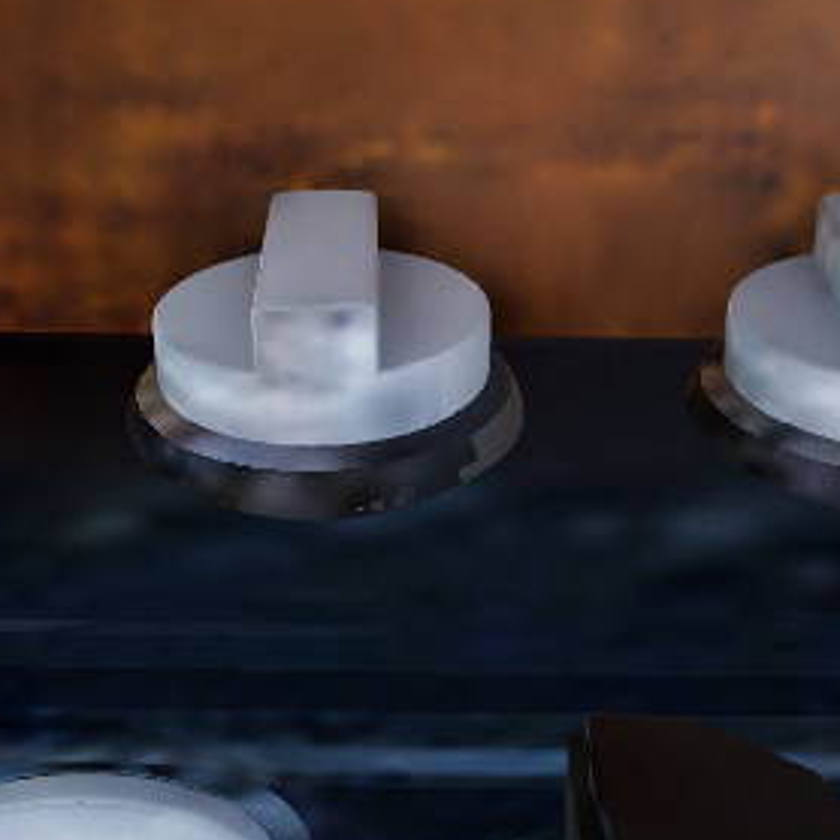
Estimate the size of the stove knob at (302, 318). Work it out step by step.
Physical size ≈ 2.8 cm
Edge pixels: (154, 318), (488, 318)
Size in pixels = 488 − 154 = 334 px
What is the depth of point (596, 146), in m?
0.143
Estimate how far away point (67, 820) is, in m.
0.124
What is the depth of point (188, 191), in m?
0.146
